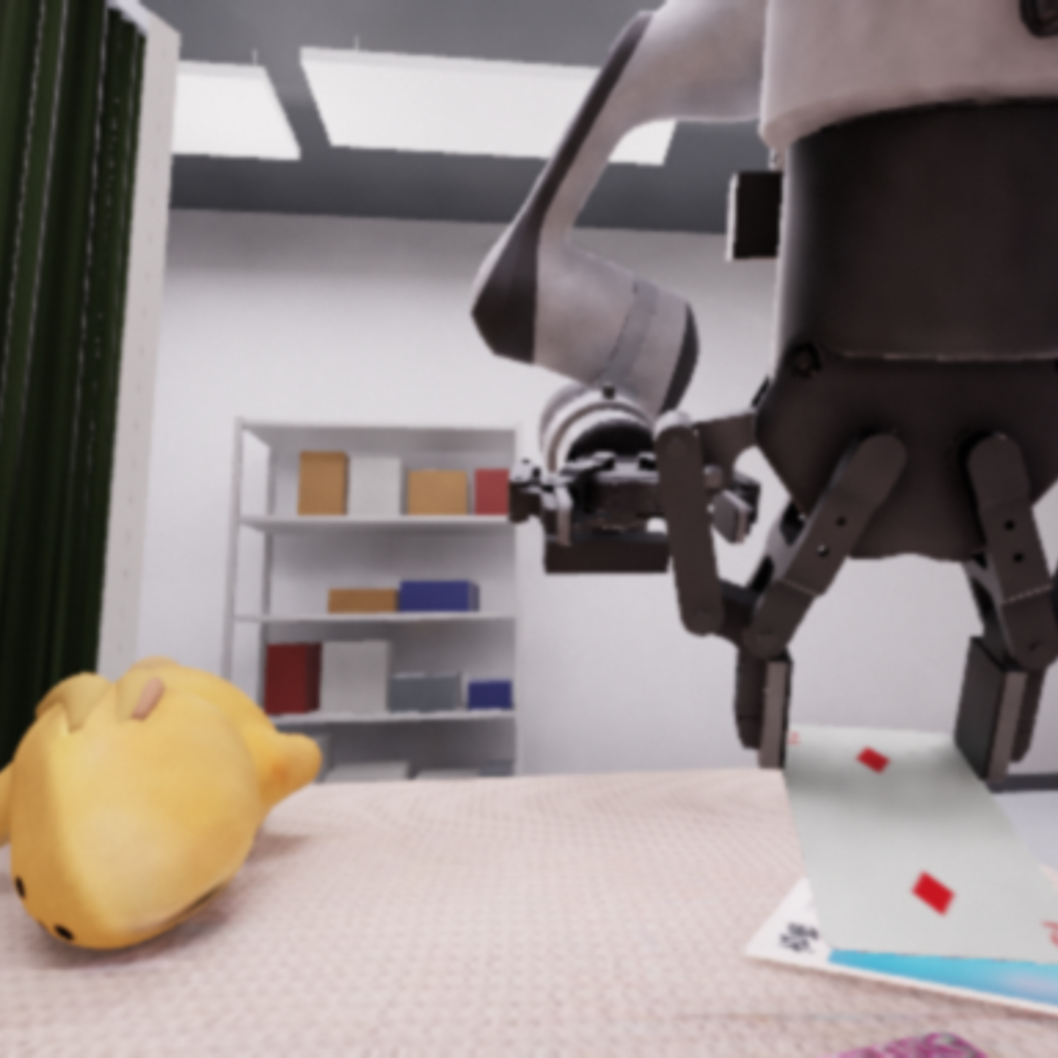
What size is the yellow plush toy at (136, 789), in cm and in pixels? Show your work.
Actual size: about 13.5 cm
Edge pixels: (33, 918), (224, 680)
Apparent size = sqrt((224 - 33)^2 + (918 - 680)^2) = 305 px
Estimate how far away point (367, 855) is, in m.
0.401
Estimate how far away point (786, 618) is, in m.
0.200
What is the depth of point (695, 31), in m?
0.488
